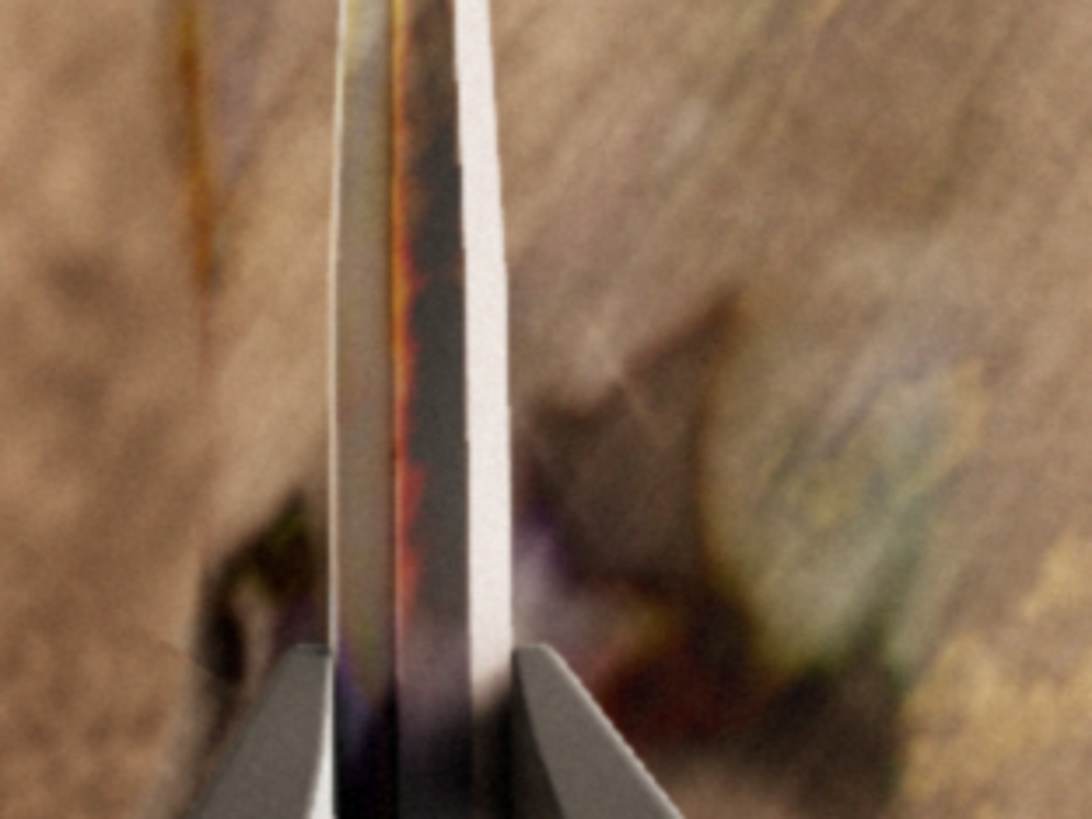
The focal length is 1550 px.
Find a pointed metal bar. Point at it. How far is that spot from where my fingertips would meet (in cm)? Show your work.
Where the fingertips would meet: pixel (418, 711), depth ≈ 11.2 cm
Pointed metal bar: pixel (397, 239), depth ≈ 10.4 cm
Ahead = object depth − fingertip depth = 10.4 − 11.2 = -0.8 cm
Right of the fingertips ≈ -0.2 cm
Down from the fingertips ≈ -3.4 cm
Distance = √(ahead² + right² + down²) = √((-0.8)² + (-0.2)² + (-3.4)²) = 3.5 cm
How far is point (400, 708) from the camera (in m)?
0.102
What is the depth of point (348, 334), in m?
0.106
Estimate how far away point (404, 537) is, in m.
0.103
